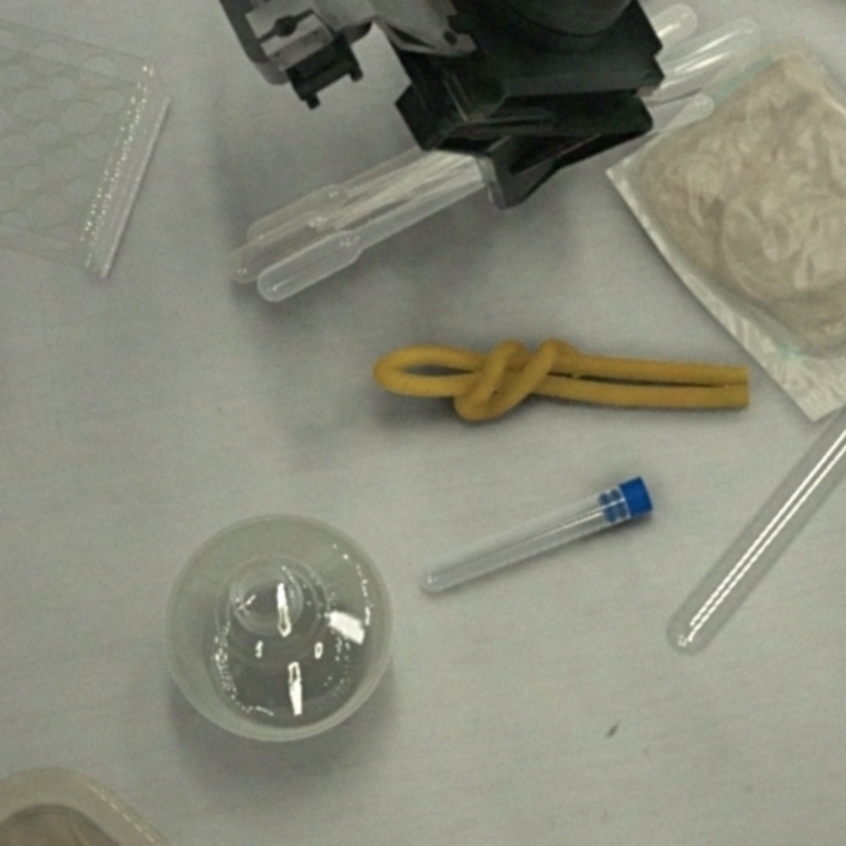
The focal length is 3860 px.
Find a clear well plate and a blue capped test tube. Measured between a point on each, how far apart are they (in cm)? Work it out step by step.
Clear well plate: pixel (66, 180), depth ≈ 137.0 cm
Blue capped test tube: pixel (452, 569), depth ≈ 134.4 cm
Gap across the image ≈ 19.3 cm
Depth gap = 137.0 - 134.4 = 2.6 cm
Distance = √(gap across the image² + depth gap²) = √(19.3² + 2.6²) = 19.5 cm
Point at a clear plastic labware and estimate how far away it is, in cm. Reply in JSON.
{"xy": [422, 179], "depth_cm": 137.5}
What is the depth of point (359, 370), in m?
1.381
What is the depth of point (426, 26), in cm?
125.3
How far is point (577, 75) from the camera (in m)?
1.284
